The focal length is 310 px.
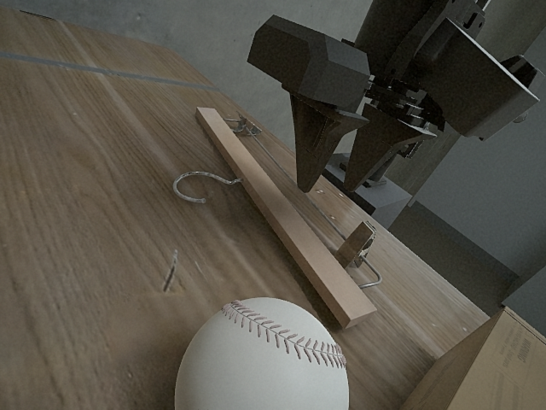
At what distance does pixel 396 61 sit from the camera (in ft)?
0.58

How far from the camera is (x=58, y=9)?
1.815ft

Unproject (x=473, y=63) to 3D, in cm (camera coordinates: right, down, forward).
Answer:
(9.8, -6.9, 15.2)

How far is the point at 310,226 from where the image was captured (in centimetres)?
32.5

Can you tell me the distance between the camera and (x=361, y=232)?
0.890 feet

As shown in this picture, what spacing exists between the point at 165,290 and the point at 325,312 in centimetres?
11.8

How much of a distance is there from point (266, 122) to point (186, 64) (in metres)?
0.44

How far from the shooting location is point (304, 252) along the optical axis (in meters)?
0.25

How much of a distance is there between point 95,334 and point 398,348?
0.674ft

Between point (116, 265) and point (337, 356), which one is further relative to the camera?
point (116, 265)

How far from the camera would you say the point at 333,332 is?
22.3cm

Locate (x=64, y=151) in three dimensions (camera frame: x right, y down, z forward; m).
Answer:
(-0.181, -0.046, 0.269)

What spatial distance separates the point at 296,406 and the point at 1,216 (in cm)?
21.0

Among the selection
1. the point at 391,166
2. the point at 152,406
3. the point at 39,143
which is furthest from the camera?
the point at 391,166

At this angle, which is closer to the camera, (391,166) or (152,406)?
(152,406)

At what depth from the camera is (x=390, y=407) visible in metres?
0.19

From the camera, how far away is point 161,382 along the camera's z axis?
0.509 ft
